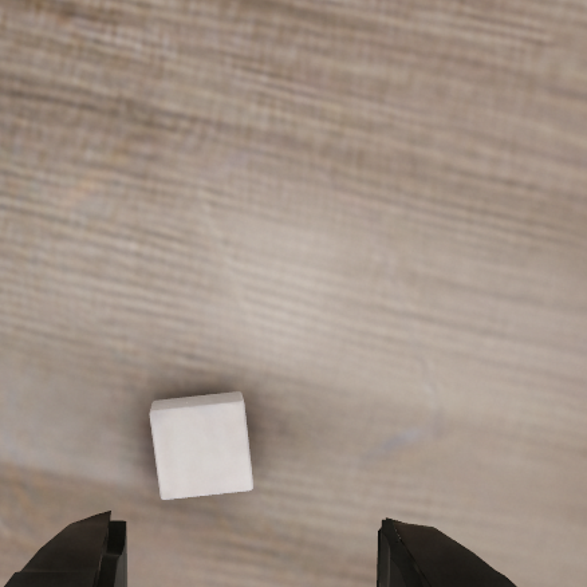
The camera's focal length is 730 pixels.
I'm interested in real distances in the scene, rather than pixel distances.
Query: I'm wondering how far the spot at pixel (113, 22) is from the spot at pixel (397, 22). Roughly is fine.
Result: 9 cm
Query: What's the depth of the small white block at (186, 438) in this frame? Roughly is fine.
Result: 22 cm
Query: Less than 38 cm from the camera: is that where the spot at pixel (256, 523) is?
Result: Yes
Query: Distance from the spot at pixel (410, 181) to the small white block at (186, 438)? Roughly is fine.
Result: 11 cm
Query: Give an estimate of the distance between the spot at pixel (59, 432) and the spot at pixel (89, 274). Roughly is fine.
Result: 5 cm
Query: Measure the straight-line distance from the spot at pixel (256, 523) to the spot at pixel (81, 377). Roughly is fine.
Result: 8 cm
